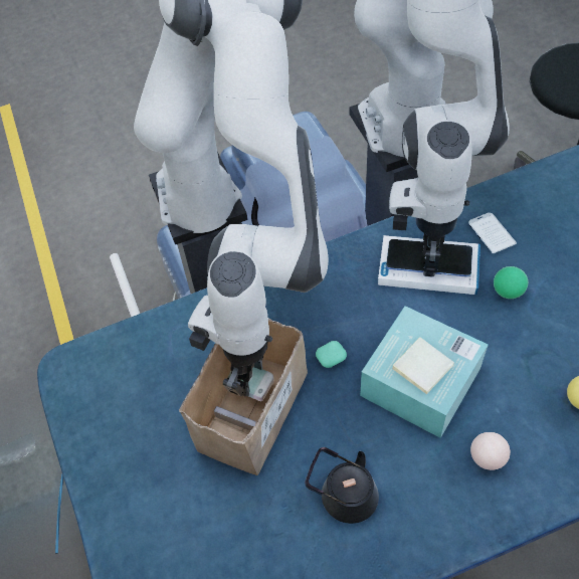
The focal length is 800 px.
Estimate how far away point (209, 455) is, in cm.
145.7
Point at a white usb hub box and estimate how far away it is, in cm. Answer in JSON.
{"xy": [445, 283], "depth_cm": 157.8}
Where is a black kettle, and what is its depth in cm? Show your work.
Location: (337, 512)
Endpoints: (304, 481), (377, 490)
Size in the image = sqrt((377 - 304)^2 + (490 - 481)^2) = 74 px
Physical size ≈ 12.7 cm
Distance = focal length * physical size / size in the image = 800 * 12.7 / 74 = 137.3 cm
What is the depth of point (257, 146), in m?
1.168
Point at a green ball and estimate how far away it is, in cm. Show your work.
Location: (512, 283)
Endpoints: (510, 266), (510, 298)
Size in the image = 298 - 266 = 32 px
Physical size ≈ 6.1 cm
Distance = focal length * physical size / size in the image = 800 * 6.1 / 32 = 152.5 cm
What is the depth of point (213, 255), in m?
1.257
